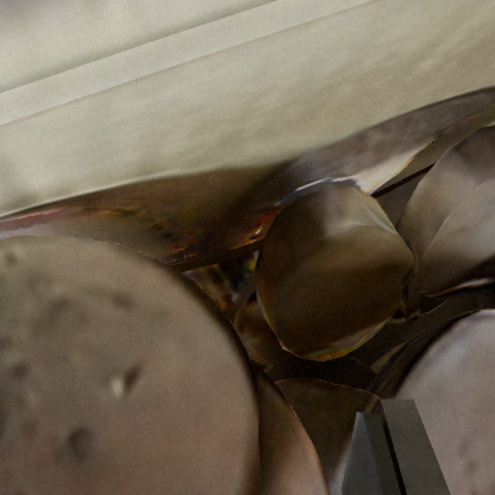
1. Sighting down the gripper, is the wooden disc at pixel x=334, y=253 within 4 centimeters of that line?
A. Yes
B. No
B
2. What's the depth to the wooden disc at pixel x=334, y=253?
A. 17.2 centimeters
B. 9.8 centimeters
A
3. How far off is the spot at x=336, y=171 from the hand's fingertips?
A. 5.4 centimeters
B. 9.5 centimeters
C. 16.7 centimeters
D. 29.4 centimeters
B
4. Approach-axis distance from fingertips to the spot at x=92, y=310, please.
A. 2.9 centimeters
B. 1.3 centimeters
A
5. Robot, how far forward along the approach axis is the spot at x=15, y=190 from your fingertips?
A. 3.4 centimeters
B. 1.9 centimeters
A
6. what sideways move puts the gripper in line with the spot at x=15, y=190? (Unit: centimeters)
0.5 centimeters left.
